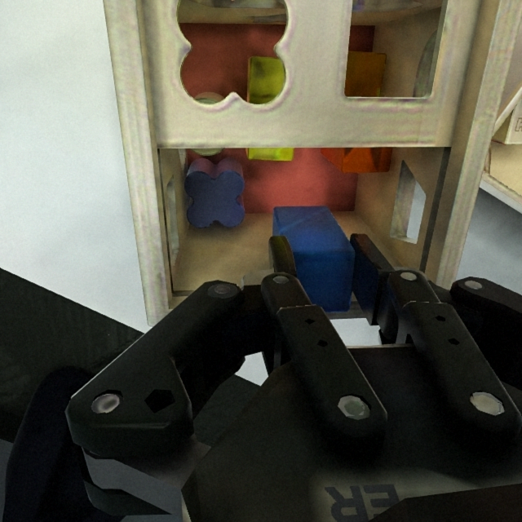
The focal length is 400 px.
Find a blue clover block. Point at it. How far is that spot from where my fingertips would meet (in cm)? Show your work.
Where the fingertips would meet: pixel (316, 255), depth: about 17.0 cm
Blue clover block: pixel (210, 201), depth: about 24.3 cm
Forward = object depth - fingertip depth = 24.3 - 17.0 = 7.3 cm
Right of the fingertips: about -5.5 cm
Down from the fingertips: about -3.4 cm
Distance = sqrt(forward^2 + right^2 + down^2) = sqrt(7.3^2 + (-5.5)^2 + (-3.4)^2) = 9.8 cm
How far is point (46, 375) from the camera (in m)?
1.26
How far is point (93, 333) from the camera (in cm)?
120.9
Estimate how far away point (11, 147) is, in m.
0.27
